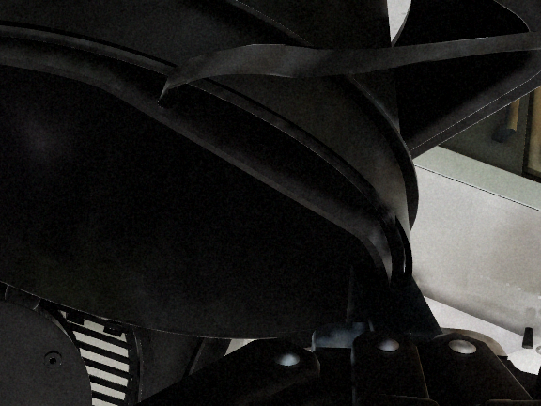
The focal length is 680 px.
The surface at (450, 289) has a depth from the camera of 117.3 cm.
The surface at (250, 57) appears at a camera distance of 9.3 cm.
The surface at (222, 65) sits 9.0 cm from the camera.
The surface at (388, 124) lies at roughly 13.6 cm from the camera.
